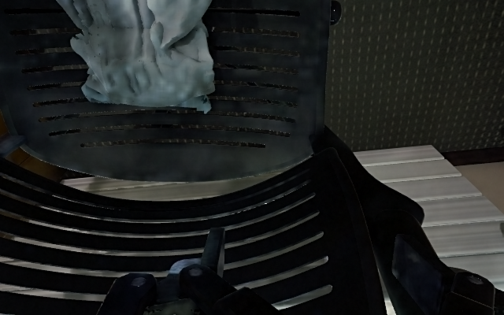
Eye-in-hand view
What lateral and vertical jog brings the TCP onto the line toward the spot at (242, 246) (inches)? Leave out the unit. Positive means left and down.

[1.5, 3.4]

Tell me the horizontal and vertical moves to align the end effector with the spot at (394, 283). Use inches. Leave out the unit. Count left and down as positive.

[-3.4, 2.8]

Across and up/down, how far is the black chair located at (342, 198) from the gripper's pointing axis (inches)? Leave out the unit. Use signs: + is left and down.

[-2.5, 1.0]

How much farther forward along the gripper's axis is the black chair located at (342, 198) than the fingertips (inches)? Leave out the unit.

5.5

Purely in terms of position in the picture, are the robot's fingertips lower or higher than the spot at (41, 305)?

higher

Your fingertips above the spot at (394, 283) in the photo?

yes

